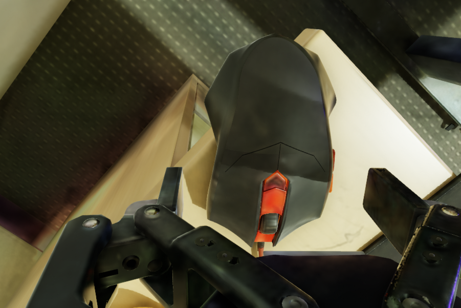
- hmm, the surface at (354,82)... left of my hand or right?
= right
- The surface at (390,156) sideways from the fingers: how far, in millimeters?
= right: 77
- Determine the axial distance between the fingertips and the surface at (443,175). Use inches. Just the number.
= 1.2
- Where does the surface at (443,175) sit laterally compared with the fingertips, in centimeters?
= right: 11.1
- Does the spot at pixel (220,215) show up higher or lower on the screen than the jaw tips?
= lower
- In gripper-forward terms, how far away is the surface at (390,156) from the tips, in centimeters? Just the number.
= 2.9
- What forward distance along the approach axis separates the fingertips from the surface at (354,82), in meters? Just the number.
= 0.029
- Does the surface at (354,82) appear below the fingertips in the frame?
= no
